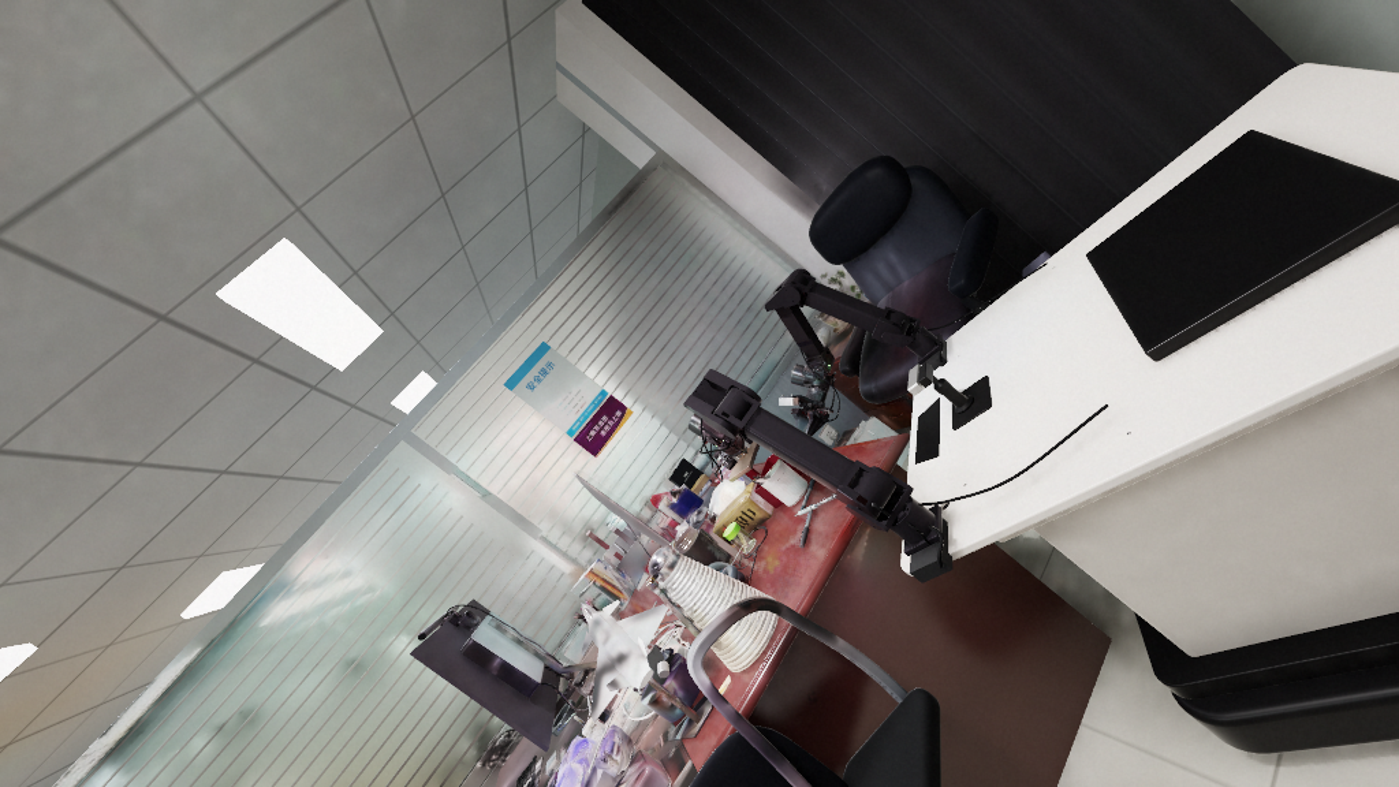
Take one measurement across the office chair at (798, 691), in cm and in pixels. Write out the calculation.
Physical size ≈ 40.8 cm
Opposite edges: (702, 691), (928, 691)
Size in pixels = 928 − 702 = 226 px
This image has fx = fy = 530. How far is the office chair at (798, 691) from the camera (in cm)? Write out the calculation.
Depth = focal length × physical size / size in pixels = 530 × 40.8 / 226 = 95.7 cm
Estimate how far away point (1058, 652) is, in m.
1.159
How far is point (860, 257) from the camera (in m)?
2.293
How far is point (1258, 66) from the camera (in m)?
1.418
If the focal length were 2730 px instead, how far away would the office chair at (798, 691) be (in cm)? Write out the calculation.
Depth = focal length × physical size / size in pixels = 2730 × 40.8 / 226 = 492.8 cm
